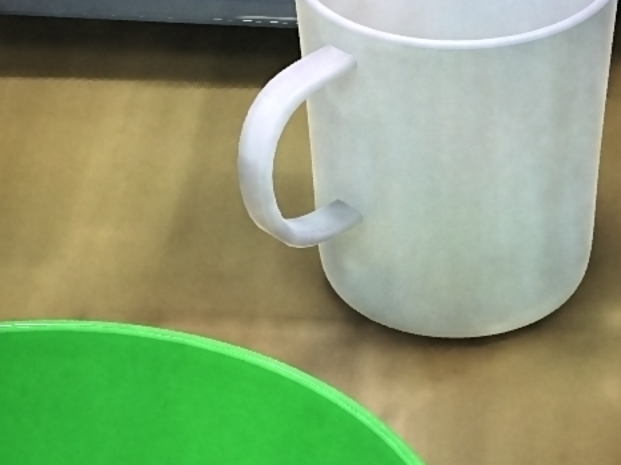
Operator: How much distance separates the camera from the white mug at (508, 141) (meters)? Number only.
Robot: 0.57
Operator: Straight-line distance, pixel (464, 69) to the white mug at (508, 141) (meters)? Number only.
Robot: 0.02
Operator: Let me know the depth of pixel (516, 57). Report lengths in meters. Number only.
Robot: 0.55
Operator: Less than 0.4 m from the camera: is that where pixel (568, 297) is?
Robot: no
